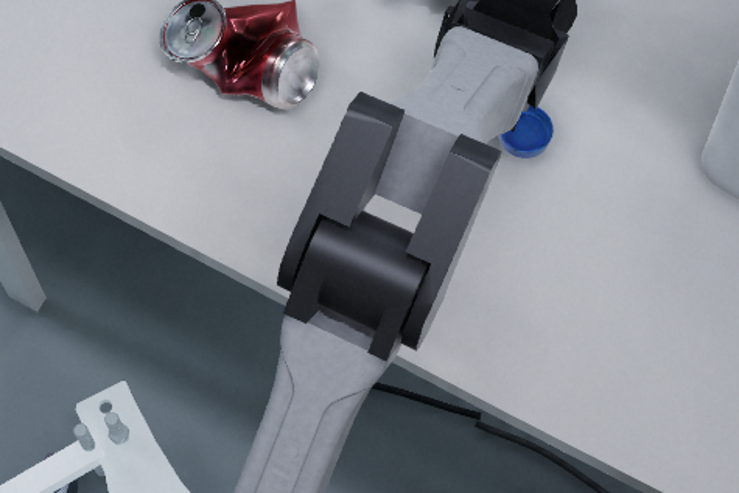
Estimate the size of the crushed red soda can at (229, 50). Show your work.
True size ≈ 12.4 cm
Opposite edges: (161, 47), (318, 56)
Size in the image = sqrt((318 - 161)^2 + (56 - 47)^2) = 157 px
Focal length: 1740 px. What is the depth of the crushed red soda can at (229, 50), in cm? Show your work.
Distance from the camera = focal length * true size / size in the image = 1740 * 12.4 / 157 = 137.4 cm
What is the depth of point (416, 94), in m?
1.061
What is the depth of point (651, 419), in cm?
124.9
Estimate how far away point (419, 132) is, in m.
1.024
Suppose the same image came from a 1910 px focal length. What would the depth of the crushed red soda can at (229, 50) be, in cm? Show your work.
Distance from the camera = focal length * true size / size in the image = 1910 * 12.4 / 157 = 150.9 cm
